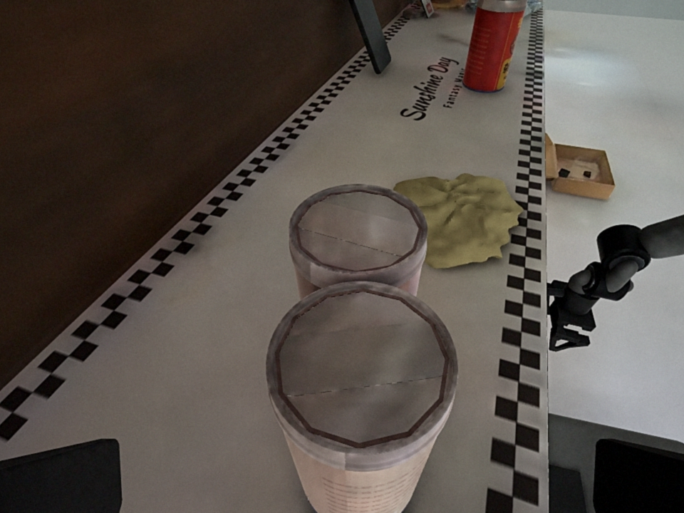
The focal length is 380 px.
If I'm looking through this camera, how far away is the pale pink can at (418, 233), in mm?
172 millimetres.

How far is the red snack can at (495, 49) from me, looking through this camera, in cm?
52.7 centimetres.

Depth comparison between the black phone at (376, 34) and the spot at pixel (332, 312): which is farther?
The black phone at (376, 34).

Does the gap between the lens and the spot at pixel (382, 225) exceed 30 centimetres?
Nope.

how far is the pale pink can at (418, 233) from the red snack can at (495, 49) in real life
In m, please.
0.489 metres.

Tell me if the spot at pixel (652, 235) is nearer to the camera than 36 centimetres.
Nope.

